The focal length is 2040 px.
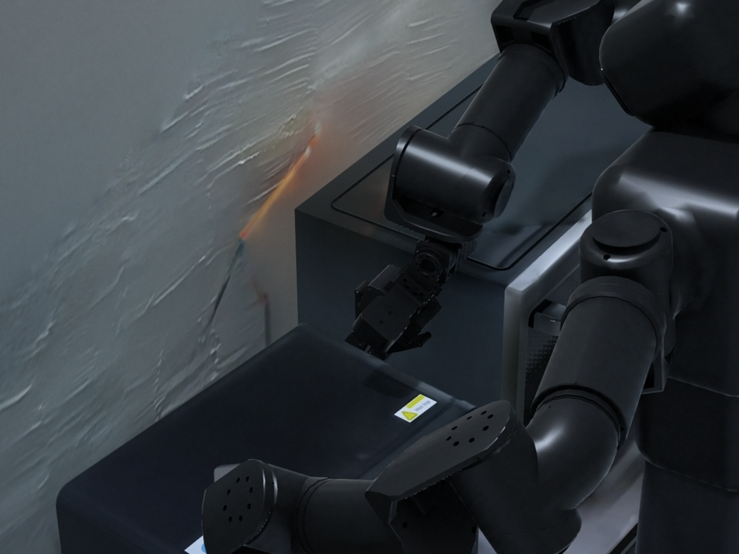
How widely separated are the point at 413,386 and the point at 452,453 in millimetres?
699

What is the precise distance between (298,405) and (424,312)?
0.188 metres

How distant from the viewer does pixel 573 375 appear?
5.644ft

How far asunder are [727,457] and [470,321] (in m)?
0.450

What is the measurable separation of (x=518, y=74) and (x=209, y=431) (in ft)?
1.747

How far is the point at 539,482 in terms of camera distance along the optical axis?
165.2 centimetres

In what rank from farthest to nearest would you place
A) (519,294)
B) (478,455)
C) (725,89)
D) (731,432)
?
(519,294), (731,432), (725,89), (478,455)

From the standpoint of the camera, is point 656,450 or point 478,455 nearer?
point 478,455

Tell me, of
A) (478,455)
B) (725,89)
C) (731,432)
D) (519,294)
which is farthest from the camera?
(519,294)

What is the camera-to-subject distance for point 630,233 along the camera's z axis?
1871mm

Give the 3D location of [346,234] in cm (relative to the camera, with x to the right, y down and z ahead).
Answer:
(-2.8, -5.2, 249.5)

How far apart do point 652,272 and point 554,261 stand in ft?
1.900

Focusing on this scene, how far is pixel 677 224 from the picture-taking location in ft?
6.252

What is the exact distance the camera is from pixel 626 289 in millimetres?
1820

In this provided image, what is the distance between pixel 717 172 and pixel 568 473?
0.412 metres

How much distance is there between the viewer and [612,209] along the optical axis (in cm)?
195.0

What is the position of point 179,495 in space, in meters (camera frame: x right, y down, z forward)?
(-0.204, 0.234, 2.188)

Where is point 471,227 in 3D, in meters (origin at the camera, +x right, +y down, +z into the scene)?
(0.114, -0.055, 2.289)

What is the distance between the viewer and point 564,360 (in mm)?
1746

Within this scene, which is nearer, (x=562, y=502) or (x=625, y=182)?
(x=562, y=502)

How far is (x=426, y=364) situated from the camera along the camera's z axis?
8.284 feet

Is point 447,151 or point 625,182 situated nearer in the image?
point 625,182

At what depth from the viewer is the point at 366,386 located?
7.682 feet
